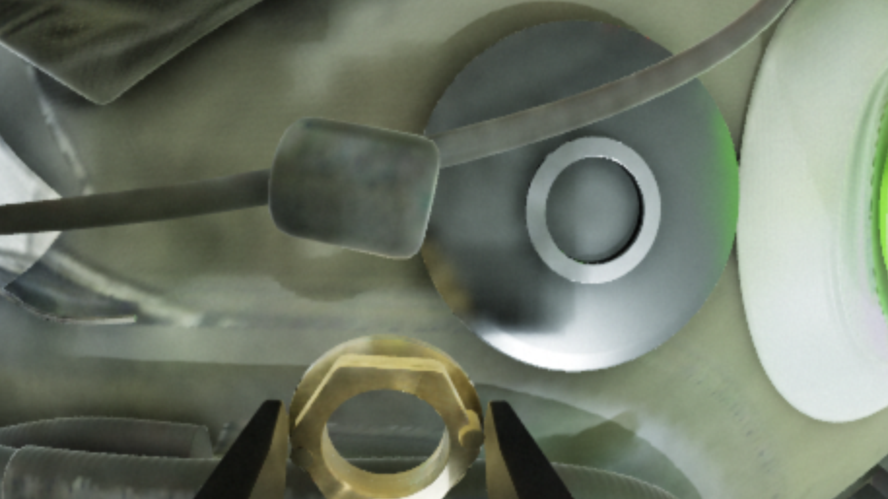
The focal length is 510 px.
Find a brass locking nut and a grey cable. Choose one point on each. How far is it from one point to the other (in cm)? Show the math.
Brass locking nut: at (339, 371), depth ≈ 10.6 cm
Grey cable: at (339, 193), depth ≈ 7.1 cm
Difference in the image plane ≈ 3.0 cm
Depth difference = 10.6 - 7.1 = 3.5 cm
Distance = √(difference in the image plane² + depth difference²) = √(3.0² + 3.5²) = 4.6 cm
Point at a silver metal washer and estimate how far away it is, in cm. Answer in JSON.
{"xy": [541, 183], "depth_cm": 14.3}
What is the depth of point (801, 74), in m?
0.140
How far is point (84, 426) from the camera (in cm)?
17.5
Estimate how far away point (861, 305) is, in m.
0.155
